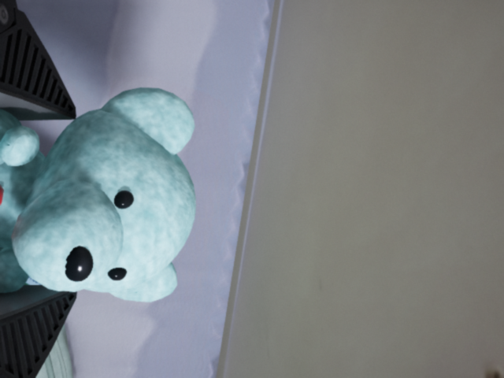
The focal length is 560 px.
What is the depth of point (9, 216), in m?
0.181
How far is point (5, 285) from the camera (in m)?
0.182
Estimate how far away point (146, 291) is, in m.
0.212
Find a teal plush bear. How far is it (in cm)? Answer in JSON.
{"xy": [88, 191], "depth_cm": 16.6}
